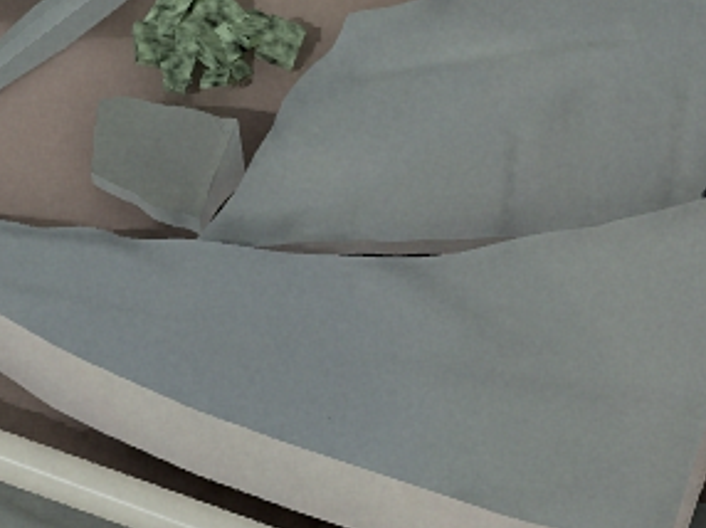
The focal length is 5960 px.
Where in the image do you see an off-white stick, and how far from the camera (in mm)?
(154,514), 851 mm

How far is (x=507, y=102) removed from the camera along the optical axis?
906 millimetres

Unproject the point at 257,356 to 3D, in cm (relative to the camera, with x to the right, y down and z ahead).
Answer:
(-1.4, 1.3, 86.3)

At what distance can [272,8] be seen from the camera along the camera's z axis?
3.055 feet

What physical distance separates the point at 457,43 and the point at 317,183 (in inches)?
1.38

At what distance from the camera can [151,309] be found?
872 millimetres

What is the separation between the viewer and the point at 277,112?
91.7cm

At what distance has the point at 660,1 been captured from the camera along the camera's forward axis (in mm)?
919

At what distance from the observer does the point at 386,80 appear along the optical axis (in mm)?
911

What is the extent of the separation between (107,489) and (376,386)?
0.04 meters

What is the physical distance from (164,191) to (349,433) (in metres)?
0.07

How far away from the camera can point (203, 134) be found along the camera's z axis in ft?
2.95

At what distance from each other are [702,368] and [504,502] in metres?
0.04

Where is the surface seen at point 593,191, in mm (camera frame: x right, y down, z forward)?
(36, -11, 894)

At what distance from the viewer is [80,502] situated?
0.85 m
